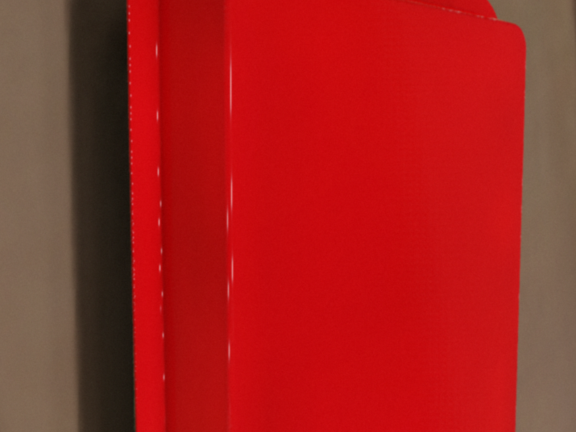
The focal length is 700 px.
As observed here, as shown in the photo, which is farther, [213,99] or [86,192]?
[86,192]

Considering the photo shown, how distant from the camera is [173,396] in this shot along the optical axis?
28.6 cm

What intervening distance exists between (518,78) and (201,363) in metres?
0.247

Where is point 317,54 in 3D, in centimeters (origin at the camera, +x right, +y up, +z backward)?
(1.2, 6.7, -28.7)

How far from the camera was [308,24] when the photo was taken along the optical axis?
0.926 ft

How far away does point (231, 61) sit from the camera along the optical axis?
0.847 ft

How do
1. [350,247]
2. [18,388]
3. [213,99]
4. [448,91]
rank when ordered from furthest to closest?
[448,91] → [350,247] → [18,388] → [213,99]

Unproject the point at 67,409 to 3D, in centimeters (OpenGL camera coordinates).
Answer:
(-9.1, -8.0, -29.9)

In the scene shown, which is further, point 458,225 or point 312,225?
point 458,225

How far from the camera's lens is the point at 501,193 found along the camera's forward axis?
395mm

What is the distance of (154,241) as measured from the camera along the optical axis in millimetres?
279

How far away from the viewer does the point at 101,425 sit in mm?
311

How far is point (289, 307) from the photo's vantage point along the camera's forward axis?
0.290m

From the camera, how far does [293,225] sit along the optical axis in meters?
0.287

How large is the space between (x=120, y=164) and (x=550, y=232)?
0.401 metres

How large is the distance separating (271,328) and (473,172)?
15.5cm

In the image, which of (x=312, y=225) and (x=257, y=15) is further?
(x=312, y=225)

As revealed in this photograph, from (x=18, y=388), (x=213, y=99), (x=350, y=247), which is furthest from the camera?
(x=350, y=247)

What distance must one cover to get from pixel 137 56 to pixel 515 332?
0.280 m

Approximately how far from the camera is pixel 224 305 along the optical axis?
270 mm

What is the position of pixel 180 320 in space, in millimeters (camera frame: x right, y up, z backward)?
(-42, -41, -280)

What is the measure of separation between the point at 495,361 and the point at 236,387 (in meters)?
0.193

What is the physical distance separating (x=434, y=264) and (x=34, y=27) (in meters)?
0.215
